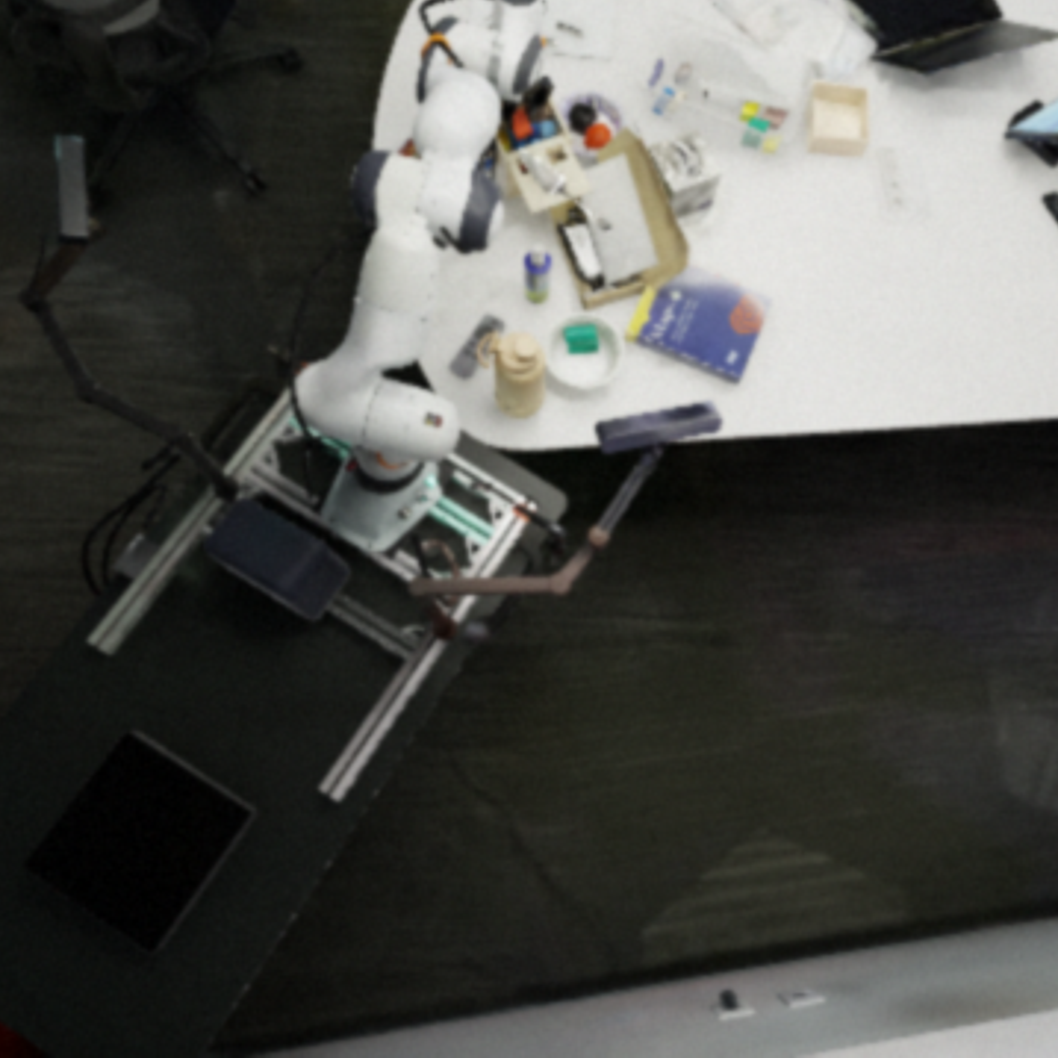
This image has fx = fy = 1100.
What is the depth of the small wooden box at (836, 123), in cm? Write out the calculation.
Real size ≈ 15.8 cm
Endpoints: (836, 83), (836, 155)
Size in the image = 155 − 83 = 72 px
Depth = focal length × real size / size in the image = 1100 × 15.8 / 72 = 241.4 cm
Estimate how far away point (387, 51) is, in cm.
314.9
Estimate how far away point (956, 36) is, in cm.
243.6
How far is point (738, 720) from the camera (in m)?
2.770
